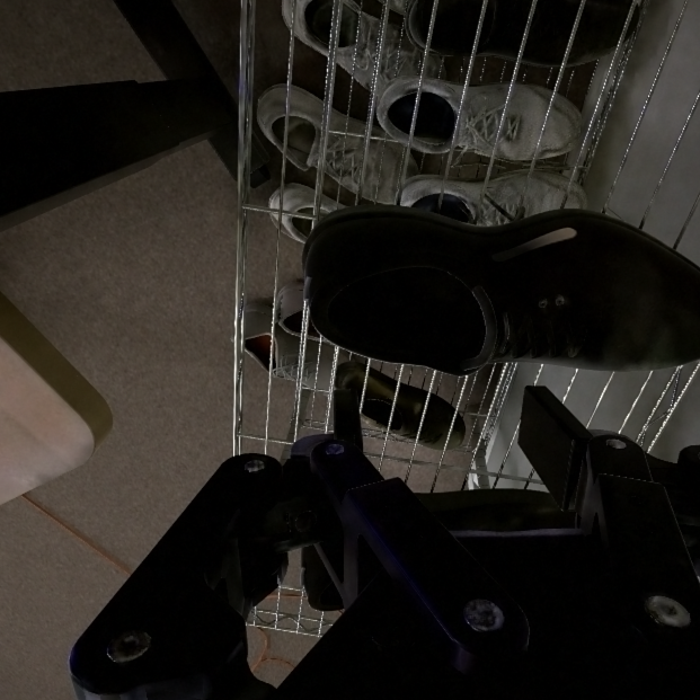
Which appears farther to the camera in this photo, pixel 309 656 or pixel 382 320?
pixel 382 320

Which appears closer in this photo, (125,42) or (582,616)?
(582,616)

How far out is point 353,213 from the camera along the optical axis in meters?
0.371

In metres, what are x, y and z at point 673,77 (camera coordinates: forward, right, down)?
(0.609, 0.384, -0.324)

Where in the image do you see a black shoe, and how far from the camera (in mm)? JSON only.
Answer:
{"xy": [644, 302], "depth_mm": 340}

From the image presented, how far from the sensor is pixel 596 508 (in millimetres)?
100

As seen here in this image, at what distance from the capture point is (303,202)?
2.939 ft

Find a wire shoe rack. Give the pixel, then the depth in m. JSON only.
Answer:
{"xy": [246, 47], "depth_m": 0.357}

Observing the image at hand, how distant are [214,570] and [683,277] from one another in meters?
0.369

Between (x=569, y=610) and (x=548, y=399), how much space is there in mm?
82

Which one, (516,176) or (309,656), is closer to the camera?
(309,656)

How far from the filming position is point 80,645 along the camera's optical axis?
71mm

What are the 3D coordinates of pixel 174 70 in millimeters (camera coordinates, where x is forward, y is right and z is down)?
(832, -285, -453)

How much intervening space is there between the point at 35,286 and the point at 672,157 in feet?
3.966

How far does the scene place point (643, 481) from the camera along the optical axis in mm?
101

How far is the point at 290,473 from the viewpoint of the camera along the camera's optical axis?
0.122 meters

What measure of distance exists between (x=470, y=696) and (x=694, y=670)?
0.097 feet

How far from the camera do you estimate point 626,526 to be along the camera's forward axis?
88 millimetres

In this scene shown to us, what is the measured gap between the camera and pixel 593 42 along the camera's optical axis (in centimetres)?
63.9
